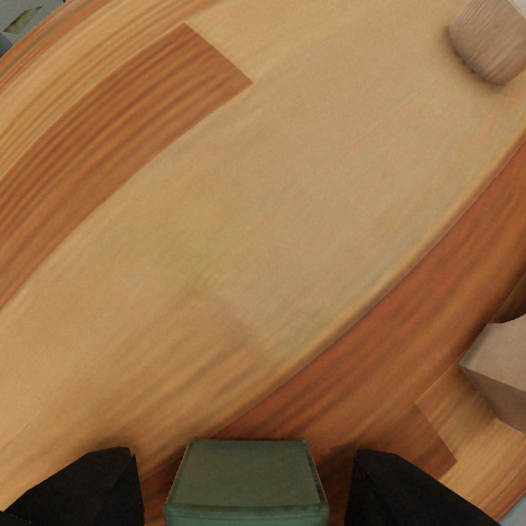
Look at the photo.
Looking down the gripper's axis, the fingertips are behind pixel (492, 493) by 0.2 inches.
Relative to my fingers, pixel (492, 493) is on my right.
